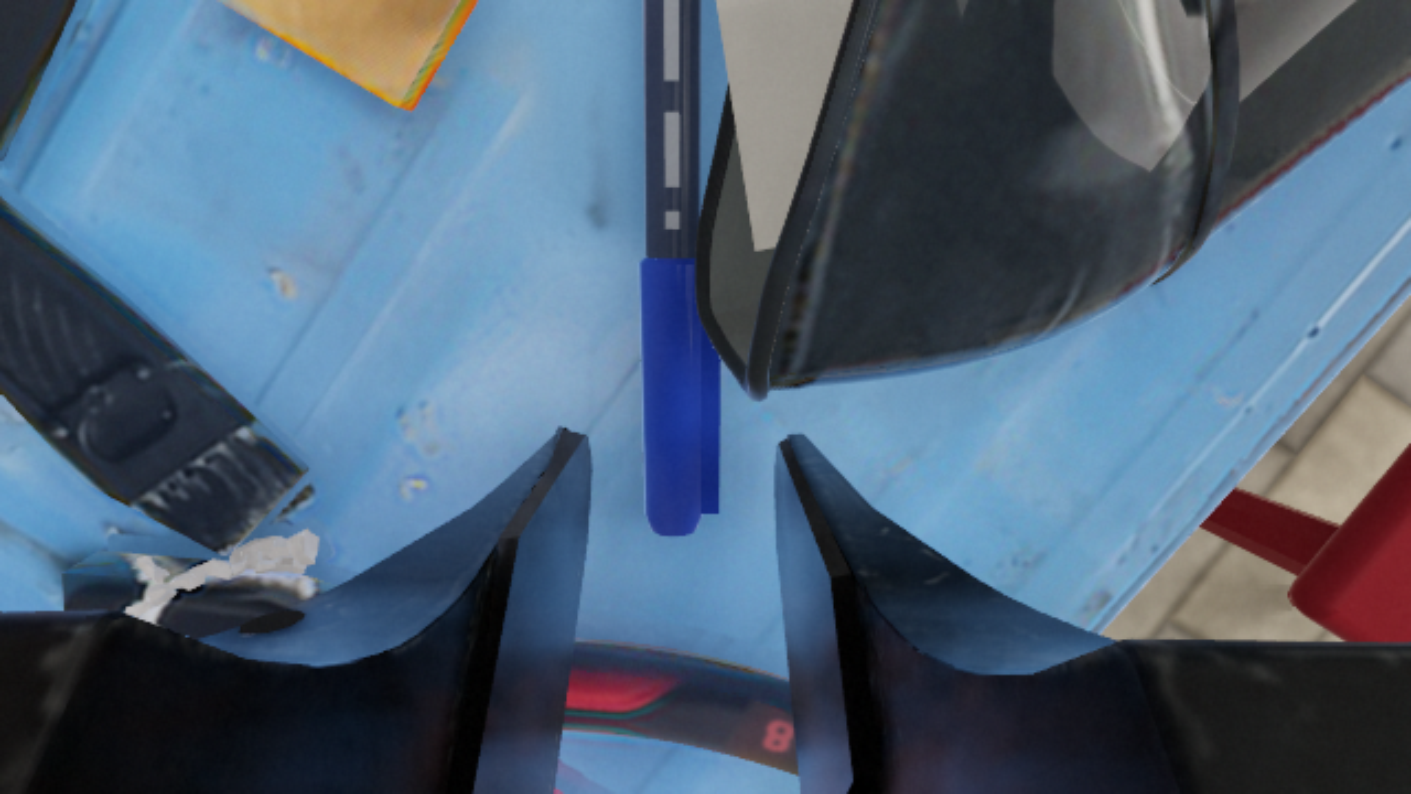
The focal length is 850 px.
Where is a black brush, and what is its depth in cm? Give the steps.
Location: (139, 393)
Opposite edges: (50, 445), (160, 327)
Apparent size = √((160 − 50)² + (445 − 327)²) = 161 px
Actual size ≈ 2.9 cm
Depth = focal length × actual size ÷ apparent size = 850 × 2.9 ÷ 161 = 15.3 cm
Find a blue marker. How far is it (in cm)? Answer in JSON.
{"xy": [669, 80], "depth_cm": 14.0}
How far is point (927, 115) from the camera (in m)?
0.09
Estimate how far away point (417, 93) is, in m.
0.15
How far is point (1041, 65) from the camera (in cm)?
9.0
